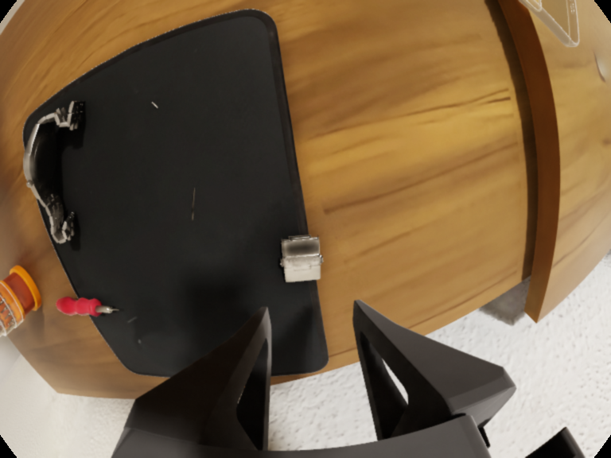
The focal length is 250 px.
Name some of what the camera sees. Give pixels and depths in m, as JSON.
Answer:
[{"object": "red screwdriver", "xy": [84, 309], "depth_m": 0.149}, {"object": "small silver watch component", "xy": [299, 249], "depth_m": 0.146}]

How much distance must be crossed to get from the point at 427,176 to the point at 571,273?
22.0 cm

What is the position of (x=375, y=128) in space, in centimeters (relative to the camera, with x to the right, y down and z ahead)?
(3.9, -5.6, 13.0)

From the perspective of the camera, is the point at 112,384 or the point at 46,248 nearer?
the point at 46,248

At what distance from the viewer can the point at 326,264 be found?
0.161 metres

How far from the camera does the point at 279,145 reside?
0.128 meters

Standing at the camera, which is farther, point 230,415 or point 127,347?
point 127,347

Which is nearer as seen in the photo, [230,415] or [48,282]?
[230,415]

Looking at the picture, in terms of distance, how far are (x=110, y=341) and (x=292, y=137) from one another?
24.9 cm

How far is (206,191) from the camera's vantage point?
13.5 centimetres

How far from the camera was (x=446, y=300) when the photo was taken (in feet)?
0.599

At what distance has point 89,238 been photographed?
13.9 centimetres

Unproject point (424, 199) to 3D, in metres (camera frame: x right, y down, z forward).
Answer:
(0.075, -0.018, 0.148)

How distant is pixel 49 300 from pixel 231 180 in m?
0.255

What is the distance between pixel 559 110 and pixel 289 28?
18.7 cm

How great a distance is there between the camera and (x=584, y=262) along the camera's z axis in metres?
0.156

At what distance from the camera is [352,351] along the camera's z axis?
19.5 centimetres

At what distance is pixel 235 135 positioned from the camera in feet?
0.408
